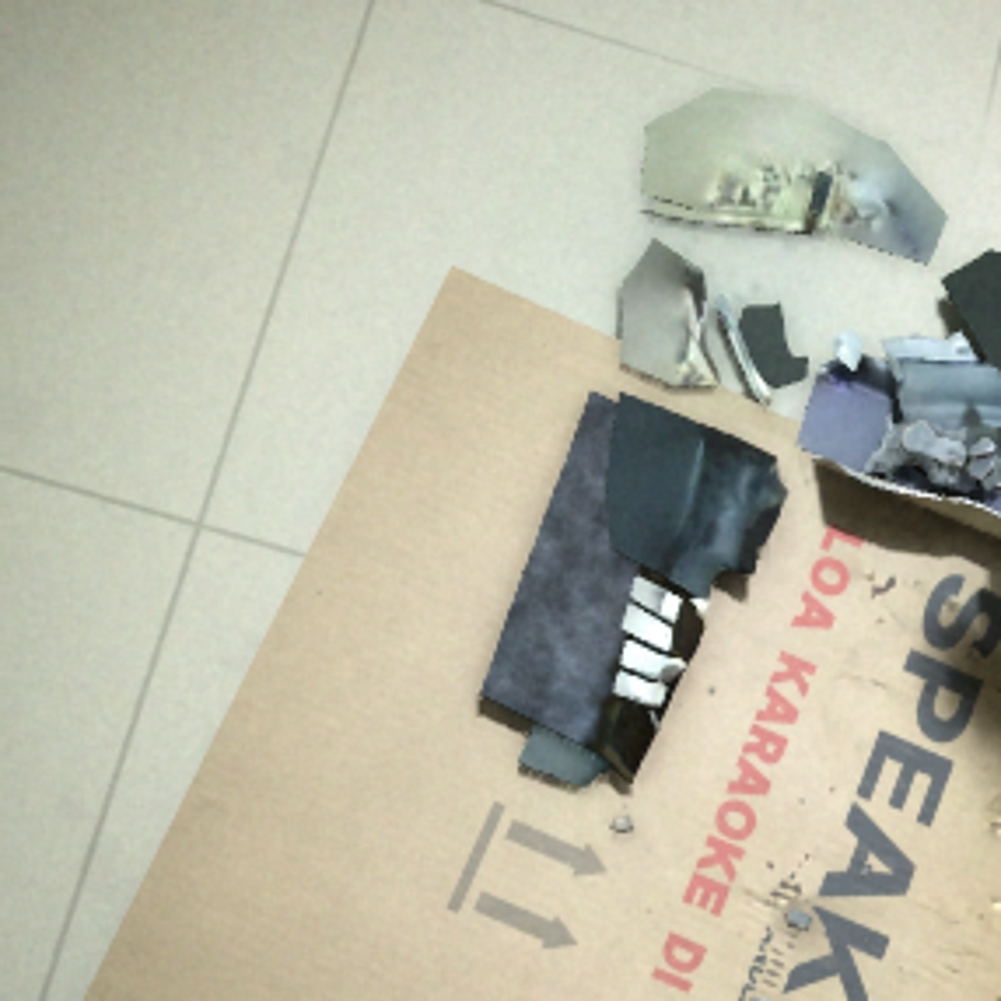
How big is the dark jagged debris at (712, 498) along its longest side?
I'd guess 23 cm.
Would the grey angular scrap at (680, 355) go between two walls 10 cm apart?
Yes.
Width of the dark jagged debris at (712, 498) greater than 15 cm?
No.
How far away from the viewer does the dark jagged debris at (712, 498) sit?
The camera is 181 cm from the dark jagged debris at (712, 498).
